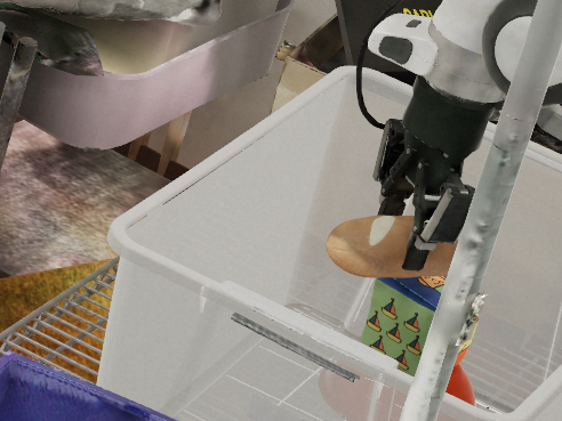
- What is the depth separation between point (409, 35) and point (321, 69), the farther of the two, in m?
- About 0.48 m
- What is the distance between the camera and point (111, 396), in m?
- About 2.79 m
- Is point (305, 73) less than 1 m from the camera? Write 1 for yes and 0 for no.
- 0
- Tell me whether point (287, 95) is closer to the camera than point (443, 314). Write 1 for yes and 0 for no.
- 0
- I want to know how far point (394, 59) is from the camera. (Unit: m)
- About 2.97 m
- How far would I have to move to get from point (305, 73) to point (111, 396) in a straight line, in m?
- About 0.63 m
- Kindly provide the distance between point (443, 314) and point (394, 59). (Unit: m)
- About 0.60 m
